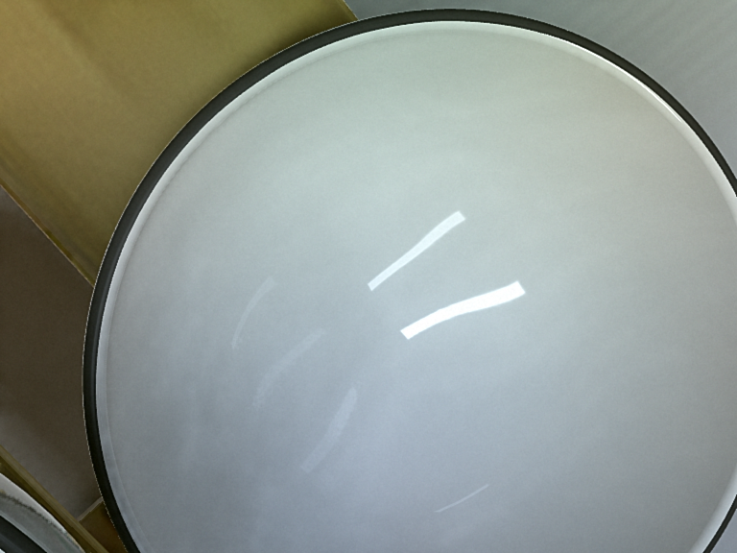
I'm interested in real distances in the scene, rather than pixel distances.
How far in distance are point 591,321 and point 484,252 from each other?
0.086 feet

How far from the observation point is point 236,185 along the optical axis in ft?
0.616

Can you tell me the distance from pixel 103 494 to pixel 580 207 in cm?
10.6

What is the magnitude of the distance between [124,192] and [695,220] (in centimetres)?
11.3

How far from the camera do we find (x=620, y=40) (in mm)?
311

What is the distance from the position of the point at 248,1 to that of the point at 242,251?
0.054 metres

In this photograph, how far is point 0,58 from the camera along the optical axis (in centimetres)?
20.2

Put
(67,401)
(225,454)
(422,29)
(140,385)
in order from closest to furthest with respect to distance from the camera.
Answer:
(422,29)
(140,385)
(225,454)
(67,401)

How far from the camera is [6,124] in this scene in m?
0.204

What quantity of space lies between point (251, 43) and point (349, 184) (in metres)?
0.038

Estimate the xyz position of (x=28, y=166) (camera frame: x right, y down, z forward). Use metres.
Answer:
(-0.069, -0.022, 0.206)

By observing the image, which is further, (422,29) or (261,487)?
(261,487)

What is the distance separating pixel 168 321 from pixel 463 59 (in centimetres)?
7.1

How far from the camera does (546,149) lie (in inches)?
7.69

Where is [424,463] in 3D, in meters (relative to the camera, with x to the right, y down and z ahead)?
(0.012, 0.039, 0.213)

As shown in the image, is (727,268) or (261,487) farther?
(261,487)

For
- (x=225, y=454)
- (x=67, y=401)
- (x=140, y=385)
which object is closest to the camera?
(x=140, y=385)

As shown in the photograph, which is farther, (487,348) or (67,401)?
(67,401)

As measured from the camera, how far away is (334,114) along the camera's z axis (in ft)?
0.616

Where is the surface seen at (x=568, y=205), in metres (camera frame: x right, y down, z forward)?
(0.040, -0.014, 0.203)

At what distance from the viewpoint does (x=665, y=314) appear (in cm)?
19.5

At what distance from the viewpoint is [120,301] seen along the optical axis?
0.520 feet

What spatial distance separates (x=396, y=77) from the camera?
0.180 metres
